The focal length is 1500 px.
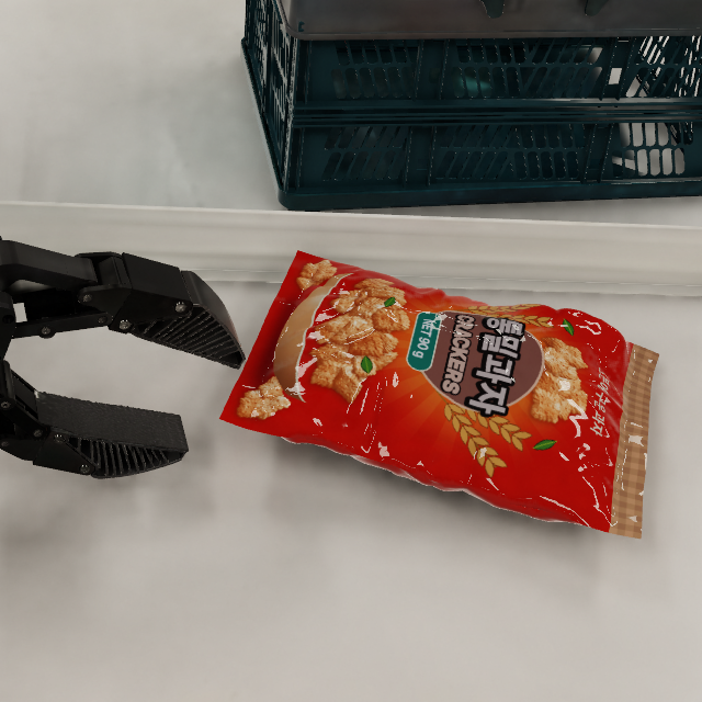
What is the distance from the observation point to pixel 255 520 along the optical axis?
29.69 inches

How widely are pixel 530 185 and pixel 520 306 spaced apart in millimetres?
161

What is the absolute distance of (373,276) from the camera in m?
0.847

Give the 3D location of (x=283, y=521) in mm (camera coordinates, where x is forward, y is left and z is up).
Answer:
(755, 34, -86)

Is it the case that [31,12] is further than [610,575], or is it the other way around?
[31,12]

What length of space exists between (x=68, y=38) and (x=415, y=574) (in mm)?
544

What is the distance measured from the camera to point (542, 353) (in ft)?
2.595

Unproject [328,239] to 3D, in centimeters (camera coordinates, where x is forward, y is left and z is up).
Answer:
(89.0, 1.3, 6.6)

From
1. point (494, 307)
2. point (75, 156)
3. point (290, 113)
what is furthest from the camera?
point (75, 156)

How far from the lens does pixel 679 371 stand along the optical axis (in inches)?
34.30

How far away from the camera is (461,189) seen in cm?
96.4

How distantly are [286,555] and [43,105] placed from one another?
429 mm

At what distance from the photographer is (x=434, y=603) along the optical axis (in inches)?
28.50

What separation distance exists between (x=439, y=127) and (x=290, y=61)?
105 millimetres

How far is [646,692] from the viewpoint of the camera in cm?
69.5

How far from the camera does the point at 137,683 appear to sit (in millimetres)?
674

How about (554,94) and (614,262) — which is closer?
(614,262)

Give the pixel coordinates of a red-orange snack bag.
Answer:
(527, 429)
